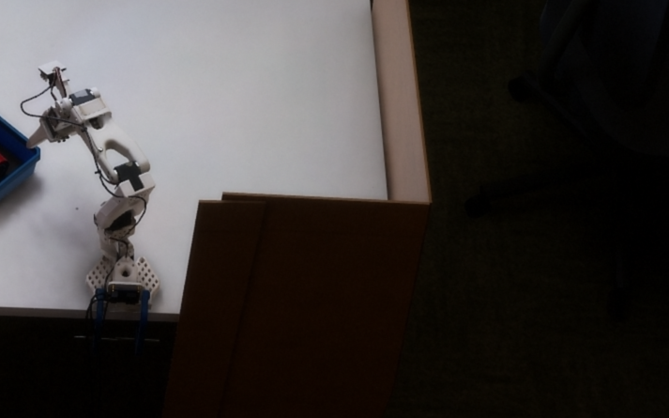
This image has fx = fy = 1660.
Q: Where along the depth axis is the cardboard wall located at <402, 115>, counting from the camera, in m? Digits only.
A: 2.55
Q: The spot at pixel <497, 271> and the spot at pixel <326, 258>: which is further from the camera?
A: spot at pixel <497, 271>
Q: What's the camera's distance to the spot at pixel <517, 279>, in m? Digits only.
A: 3.56
Q: How far does the spot at pixel <156, 291> lie from the point of view of this shot, in m? Digits only.
A: 2.51
Q: Can you tell how far the spot at pixel <123, 400> is from the camera, in m? Digits only.
A: 3.24
Q: Does the spot at pixel <7, 142> appear closer to the camera than the spot at pixel <577, 95> in this picture?
A: yes
Q: Checking: how far is the cardboard wall located at <402, 115> from the spot at pixel <156, 291>, in m? Digits only.
A: 0.46
Q: how far is the spot at pixel <7, 142> from the spot at pixel <326, 258> in real life
(Unit: m) Digits only.
A: 0.58
